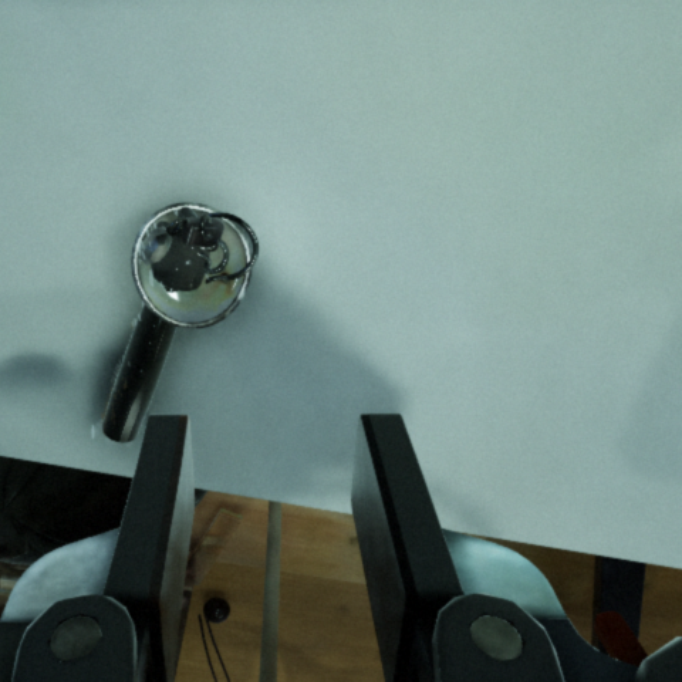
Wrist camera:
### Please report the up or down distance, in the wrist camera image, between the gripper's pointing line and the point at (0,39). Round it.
up 6 cm

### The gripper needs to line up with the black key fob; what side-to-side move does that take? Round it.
left 2 cm

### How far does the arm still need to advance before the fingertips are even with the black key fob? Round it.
approx. 5 cm

